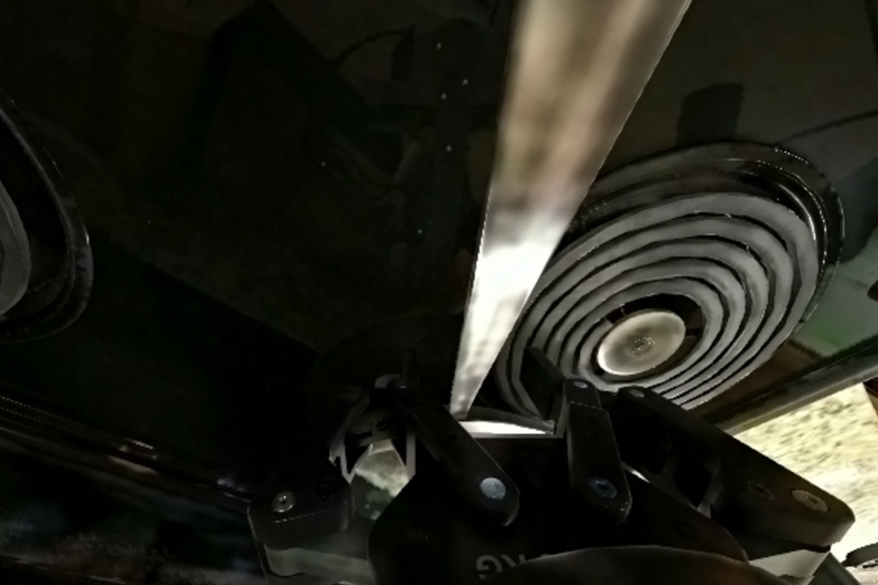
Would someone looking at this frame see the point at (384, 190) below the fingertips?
no
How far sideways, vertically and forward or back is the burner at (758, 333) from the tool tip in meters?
right 0.20, up 0.00, forward 0.04
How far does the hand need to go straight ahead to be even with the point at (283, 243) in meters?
0.03
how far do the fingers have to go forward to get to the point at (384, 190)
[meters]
0.03
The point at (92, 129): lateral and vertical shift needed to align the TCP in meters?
left 0.19, up 0.11
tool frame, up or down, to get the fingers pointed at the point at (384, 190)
up
